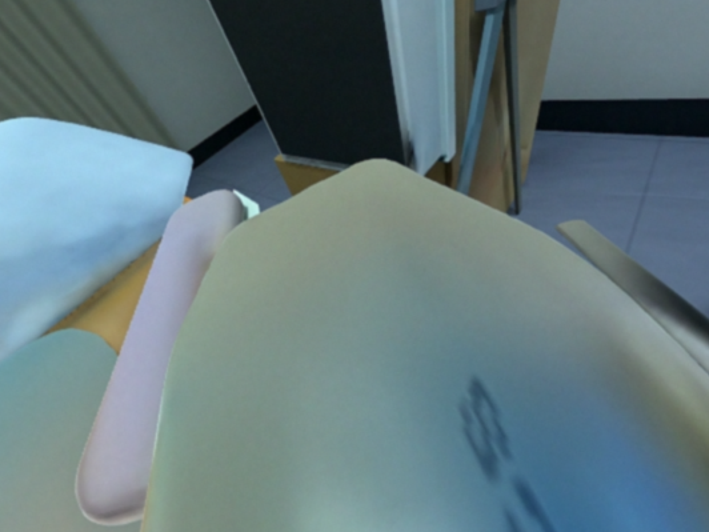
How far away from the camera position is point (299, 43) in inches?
16.71

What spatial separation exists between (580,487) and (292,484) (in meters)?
0.036

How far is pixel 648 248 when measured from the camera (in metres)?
0.896

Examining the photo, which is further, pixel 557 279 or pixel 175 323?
pixel 175 323

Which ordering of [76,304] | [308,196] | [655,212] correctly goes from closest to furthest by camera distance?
[308,196], [76,304], [655,212]

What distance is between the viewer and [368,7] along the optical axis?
33.5 centimetres

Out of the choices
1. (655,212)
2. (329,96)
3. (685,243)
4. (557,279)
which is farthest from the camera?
(655,212)

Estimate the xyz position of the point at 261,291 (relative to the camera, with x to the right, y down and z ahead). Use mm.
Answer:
(-22, 5, 65)

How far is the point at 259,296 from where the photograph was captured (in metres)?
0.063

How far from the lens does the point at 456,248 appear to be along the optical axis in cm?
7.1

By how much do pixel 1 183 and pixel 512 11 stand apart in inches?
25.35

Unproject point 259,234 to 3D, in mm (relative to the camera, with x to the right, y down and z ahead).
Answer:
(-30, -10, 88)

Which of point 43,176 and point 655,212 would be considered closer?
point 43,176

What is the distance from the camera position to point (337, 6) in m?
0.352

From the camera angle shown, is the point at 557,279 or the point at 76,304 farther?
the point at 76,304

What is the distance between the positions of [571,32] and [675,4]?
24.8cm

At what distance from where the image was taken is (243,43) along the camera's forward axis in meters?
0.487

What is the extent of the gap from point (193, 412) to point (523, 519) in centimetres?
4.8

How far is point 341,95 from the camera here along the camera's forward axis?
45.4cm

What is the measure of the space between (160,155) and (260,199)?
4.798 feet

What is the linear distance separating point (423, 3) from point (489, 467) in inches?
19.48

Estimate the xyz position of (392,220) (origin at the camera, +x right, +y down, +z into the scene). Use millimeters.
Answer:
(9, -12, 74)

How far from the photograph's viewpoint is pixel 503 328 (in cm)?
5.7
